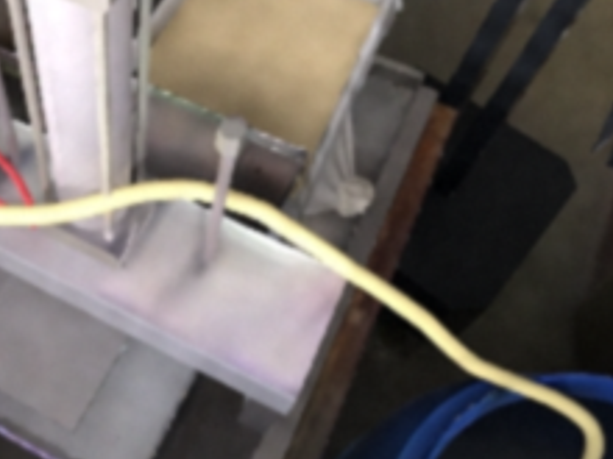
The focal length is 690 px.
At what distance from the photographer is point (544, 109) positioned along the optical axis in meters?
2.456

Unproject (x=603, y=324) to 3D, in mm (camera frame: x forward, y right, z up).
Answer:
(1897, 703, -227)

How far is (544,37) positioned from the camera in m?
1.410

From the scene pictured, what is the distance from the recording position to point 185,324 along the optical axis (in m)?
0.670

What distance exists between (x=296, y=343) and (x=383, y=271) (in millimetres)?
418

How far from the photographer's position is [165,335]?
662 millimetres

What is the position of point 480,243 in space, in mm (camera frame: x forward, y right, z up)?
(1823, 404, -28)

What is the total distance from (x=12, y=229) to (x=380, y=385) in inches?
52.03

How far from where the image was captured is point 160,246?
27.71 inches

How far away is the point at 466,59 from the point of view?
1548mm

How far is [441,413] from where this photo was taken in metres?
0.870

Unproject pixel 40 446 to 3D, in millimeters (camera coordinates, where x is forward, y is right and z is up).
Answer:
(661, -271, -217)

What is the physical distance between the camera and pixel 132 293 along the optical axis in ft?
2.206

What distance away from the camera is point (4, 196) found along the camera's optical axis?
69.1 centimetres
